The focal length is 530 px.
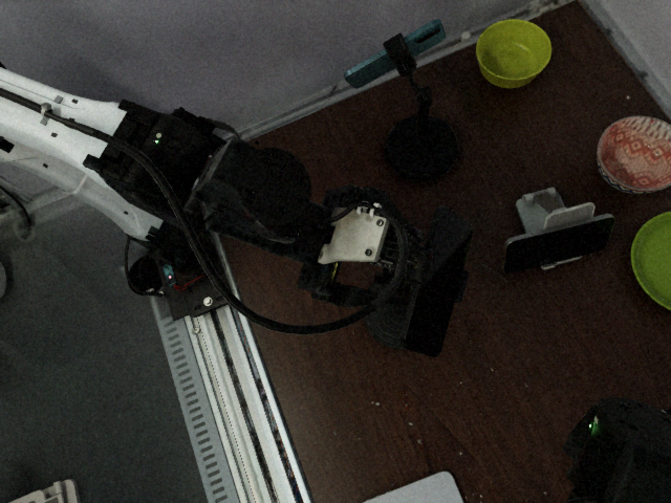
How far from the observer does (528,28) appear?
0.828 metres

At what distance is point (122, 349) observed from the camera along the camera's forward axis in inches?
30.90

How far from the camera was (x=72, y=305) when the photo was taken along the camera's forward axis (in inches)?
32.21

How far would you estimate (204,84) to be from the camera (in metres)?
0.826

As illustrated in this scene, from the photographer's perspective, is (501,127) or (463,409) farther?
(501,127)

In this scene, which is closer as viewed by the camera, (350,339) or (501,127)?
(350,339)

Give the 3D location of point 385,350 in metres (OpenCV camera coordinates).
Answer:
(0.070, 0.139, 0.738)

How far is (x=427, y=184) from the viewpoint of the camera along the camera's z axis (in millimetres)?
812

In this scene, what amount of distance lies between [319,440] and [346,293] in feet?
1.056

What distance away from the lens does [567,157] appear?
31.38 inches

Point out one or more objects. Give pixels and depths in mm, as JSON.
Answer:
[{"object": "black phone", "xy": [431, 304], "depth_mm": 525}, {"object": "blue phone", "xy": [373, 63], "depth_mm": 717}, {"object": "white folding phone stand", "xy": [537, 215], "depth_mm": 763}, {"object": "yellow green container", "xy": [501, 65], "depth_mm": 858}]

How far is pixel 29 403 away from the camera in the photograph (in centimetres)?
77.5

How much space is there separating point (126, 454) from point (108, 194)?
1.221ft

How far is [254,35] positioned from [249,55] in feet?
0.124

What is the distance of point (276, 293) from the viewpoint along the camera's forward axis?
78.5 centimetres

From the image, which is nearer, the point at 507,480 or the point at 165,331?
the point at 507,480

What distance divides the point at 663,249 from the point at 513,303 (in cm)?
21.8

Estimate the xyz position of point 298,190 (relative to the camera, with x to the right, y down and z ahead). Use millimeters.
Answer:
(-27, -45, 384)
